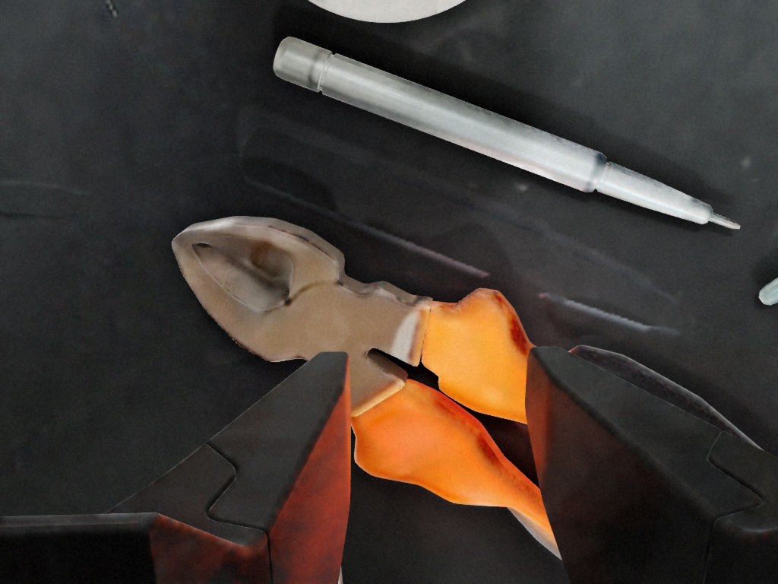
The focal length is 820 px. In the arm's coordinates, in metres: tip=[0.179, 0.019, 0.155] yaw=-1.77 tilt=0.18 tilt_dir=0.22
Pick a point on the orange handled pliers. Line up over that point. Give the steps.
Orange handled pliers: at (229, 268)
Going straight down, the gripper lands at: (436, 278)
Error right in the picture ≈ -0.045 m
Error up in the picture ≈ 0.004 m
Picture right, in the arm's axes = (cos(yaw), sin(yaw)) = (cos(-1.77), sin(-1.77)) = (-0.198, -0.980)
Picture up, in the arm's axes = (-sin(yaw), cos(yaw)) = (0.980, -0.198)
Move = error right * picture right + error up * picture up = -0.045 * (-0.198, -0.980) + 0.004 * (0.980, -0.198) = (0.013, 0.043) m
Goal = tip + move = (0.179, 0.019) + (0.013, 0.043) = (0.192, 0.062) m
Length of the move = sqrt(0.013^2 + 0.043^2) = 0.045 m
Lined up before the move (within 0.02 m)? 0.045 >= 0.02, so no
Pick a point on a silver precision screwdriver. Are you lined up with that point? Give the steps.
Silver precision screwdriver: at (385, 100)
Going straight down, the gripper lands at: (436, 278)
Error right in the picture ≈ -0.010 m
Error up in the picture ≈ 0.039 m
Picture right, in the arm's axes = (cos(yaw), sin(yaw)) = (cos(-1.77), sin(-1.77)) = (-0.198, -0.980)
Picture up, in the arm's axes = (-sin(yaw), cos(yaw)) = (0.980, -0.198)
Move = error right * picture right + error up * picture up = -0.010 * (-0.198, -0.980) + 0.039 * (0.980, -0.198) = (0.040, 0.002) m
Goal = tip + move = (0.179, 0.019) + (0.040, 0.002) = (0.219, 0.021) m
Length of the move = sqrt(0.040^2 + 0.002^2) = 0.040 m
Lined up (within 0.02 m)? 0.040 >= 0.02, so no
